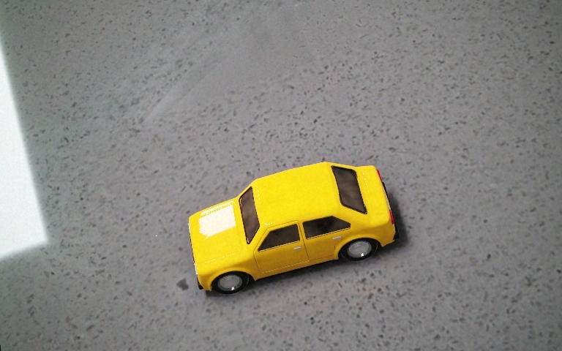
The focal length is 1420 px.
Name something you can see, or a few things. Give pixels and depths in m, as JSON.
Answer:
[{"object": "yellow toy car", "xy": [300, 219], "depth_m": 0.704}]

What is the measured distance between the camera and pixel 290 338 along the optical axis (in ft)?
2.307

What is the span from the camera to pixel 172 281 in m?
0.745

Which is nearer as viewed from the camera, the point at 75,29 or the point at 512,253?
the point at 512,253

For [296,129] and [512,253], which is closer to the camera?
[512,253]

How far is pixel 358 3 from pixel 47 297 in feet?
0.877

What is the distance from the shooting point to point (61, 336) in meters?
0.734

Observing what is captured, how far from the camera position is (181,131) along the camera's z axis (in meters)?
0.821

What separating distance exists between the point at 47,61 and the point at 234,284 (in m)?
0.243

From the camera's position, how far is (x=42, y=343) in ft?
2.406

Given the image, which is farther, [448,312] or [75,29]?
[75,29]

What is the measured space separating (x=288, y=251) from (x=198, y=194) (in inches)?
3.55

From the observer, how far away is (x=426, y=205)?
0.745 m

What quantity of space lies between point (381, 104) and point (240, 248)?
14.0cm

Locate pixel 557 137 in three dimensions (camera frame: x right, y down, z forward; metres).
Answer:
(0.148, -0.020, 0.759)

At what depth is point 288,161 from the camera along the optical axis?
0.787 metres

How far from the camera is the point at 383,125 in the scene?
0.792 m

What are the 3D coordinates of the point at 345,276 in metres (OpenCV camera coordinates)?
(0.033, 0.052, 0.723)
